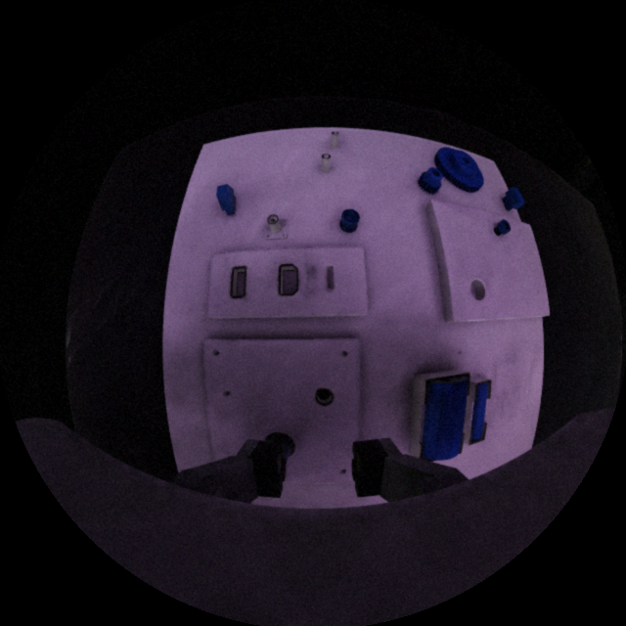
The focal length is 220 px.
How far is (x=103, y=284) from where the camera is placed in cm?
17.3

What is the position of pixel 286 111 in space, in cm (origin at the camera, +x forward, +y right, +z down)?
(19.5, -3.4, -25.7)

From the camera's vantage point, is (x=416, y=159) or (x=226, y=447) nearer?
(x=226, y=447)

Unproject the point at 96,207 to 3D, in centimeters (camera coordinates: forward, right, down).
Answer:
(18.9, -33.6, -16.3)

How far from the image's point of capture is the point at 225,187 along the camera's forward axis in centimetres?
14.3

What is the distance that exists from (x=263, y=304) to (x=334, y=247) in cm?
6.4

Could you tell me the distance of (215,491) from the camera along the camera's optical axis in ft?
0.123

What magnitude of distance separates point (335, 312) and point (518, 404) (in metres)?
0.214

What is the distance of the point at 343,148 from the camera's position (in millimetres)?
176

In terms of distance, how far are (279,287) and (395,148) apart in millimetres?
195

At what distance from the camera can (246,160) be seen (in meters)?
0.177

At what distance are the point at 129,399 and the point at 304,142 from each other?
0.320 m

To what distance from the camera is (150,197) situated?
185 millimetres

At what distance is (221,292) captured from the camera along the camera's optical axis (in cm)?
15.0

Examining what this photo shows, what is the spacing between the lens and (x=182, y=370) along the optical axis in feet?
0.497

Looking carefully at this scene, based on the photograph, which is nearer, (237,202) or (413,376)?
(413,376)

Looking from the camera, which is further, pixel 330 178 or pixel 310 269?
pixel 330 178

